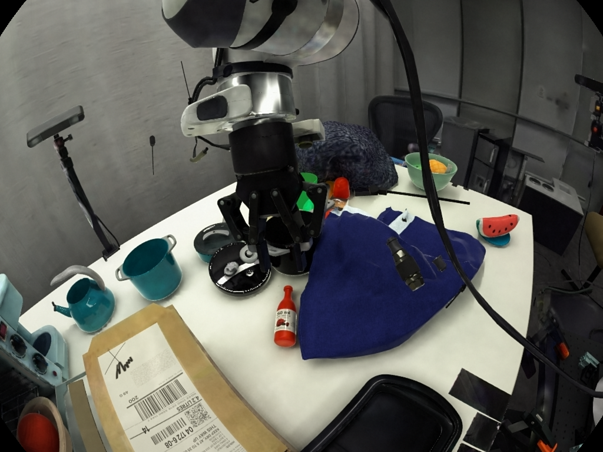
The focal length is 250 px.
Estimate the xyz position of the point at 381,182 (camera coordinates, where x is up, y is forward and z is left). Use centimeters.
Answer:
(12.5, 66.6, -22.7)

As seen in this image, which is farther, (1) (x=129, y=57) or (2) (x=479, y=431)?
(1) (x=129, y=57)

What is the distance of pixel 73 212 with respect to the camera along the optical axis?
0.60m

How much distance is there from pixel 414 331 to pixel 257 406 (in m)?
0.25

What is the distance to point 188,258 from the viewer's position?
1.735ft

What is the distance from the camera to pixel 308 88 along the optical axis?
1.25 m

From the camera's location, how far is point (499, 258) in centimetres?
43.2

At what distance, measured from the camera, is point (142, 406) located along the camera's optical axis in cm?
16.6

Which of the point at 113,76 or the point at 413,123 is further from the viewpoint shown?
the point at 413,123

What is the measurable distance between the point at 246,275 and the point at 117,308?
31.2 cm

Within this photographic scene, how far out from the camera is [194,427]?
0.525 ft

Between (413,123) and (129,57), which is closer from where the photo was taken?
(129,57)

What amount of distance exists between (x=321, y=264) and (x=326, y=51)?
0.30 metres

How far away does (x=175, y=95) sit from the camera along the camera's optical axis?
74.8 cm

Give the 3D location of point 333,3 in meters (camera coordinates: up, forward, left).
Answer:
(0.182, 0.141, -0.026)

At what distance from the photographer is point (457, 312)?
0.35m

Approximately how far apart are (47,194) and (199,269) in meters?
0.66
